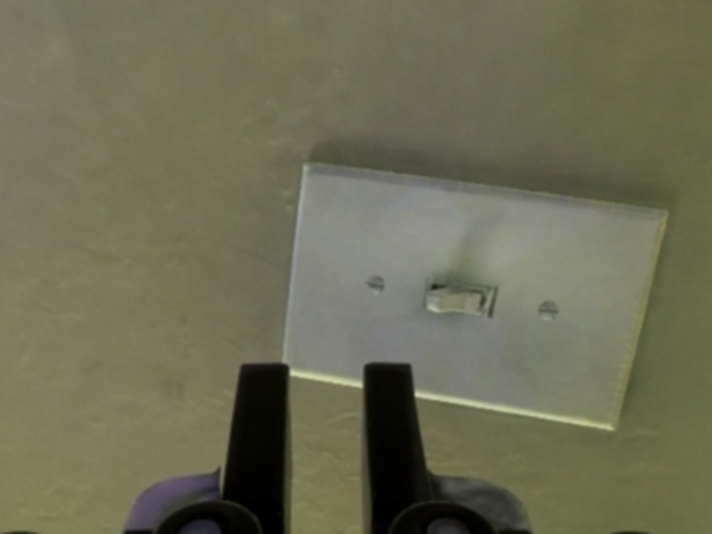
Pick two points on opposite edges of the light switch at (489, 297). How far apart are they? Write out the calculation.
Physical span ≈ 12.4 cm
Endpoints: (291, 269), (642, 319)
Apparent span = sqrt((642 - 291)^2 + (319 - 269)^2) = 355 px
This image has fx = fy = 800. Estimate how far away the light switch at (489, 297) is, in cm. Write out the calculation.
Depth = focal length * physical span / apparent span = 800 * 12.4 / 355 = 27.9 cm
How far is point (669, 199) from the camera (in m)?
0.27
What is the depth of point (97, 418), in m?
0.33
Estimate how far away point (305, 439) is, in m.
0.31
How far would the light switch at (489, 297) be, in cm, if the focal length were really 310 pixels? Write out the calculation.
Depth = focal length * physical span / apparent span = 310 * 12.4 / 355 = 10.8 cm
